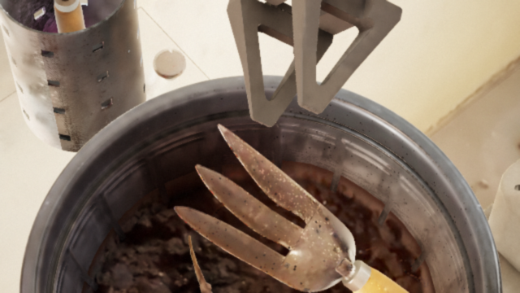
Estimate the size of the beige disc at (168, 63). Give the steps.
Real size ≈ 2.8 cm
Edges: (152, 63), (186, 63)
Size in the image = 186 - 152 = 34 px
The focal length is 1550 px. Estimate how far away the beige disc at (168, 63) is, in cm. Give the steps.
Depth = focal length * real size / size in the image = 1550 * 2.8 / 34 = 127.6 cm
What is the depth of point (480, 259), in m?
1.047
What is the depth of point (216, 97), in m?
1.111
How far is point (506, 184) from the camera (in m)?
1.729
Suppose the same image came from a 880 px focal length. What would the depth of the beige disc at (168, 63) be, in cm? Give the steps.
Depth = focal length * real size / size in the image = 880 * 2.8 / 34 = 72.5 cm
